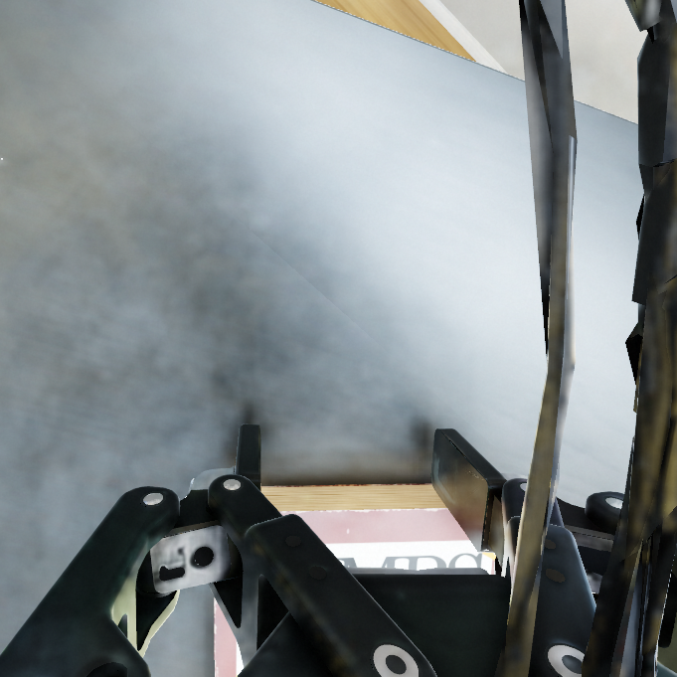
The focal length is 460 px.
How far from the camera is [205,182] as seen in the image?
141mm

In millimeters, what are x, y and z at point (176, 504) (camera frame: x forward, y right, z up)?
(105, -38, -38)

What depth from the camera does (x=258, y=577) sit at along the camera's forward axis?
8.9cm

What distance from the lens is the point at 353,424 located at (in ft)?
0.56

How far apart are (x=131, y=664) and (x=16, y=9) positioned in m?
0.17

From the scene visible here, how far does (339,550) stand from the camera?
6.45 inches

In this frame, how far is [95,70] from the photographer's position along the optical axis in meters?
0.13

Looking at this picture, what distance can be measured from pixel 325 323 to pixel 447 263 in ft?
0.15

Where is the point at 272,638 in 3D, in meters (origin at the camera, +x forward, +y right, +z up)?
(0.077, -0.011, -0.048)

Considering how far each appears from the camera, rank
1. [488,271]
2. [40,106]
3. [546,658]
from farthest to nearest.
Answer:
[488,271]
[40,106]
[546,658]

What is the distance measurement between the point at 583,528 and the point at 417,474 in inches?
2.60

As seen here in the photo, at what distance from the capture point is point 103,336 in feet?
0.48

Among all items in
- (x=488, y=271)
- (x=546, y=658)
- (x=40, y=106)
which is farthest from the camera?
(x=488, y=271)

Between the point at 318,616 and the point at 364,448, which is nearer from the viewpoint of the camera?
the point at 318,616

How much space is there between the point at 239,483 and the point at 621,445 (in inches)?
6.07

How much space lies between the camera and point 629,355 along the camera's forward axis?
70 millimetres

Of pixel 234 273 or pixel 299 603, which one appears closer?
pixel 299 603

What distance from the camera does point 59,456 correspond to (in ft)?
0.50

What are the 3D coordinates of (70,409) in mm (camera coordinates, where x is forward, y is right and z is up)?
(150, -94, -24)

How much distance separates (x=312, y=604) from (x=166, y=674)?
15.2 centimetres

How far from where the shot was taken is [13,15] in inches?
4.66

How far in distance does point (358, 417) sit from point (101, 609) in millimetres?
109

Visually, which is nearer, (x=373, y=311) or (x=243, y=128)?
(x=243, y=128)
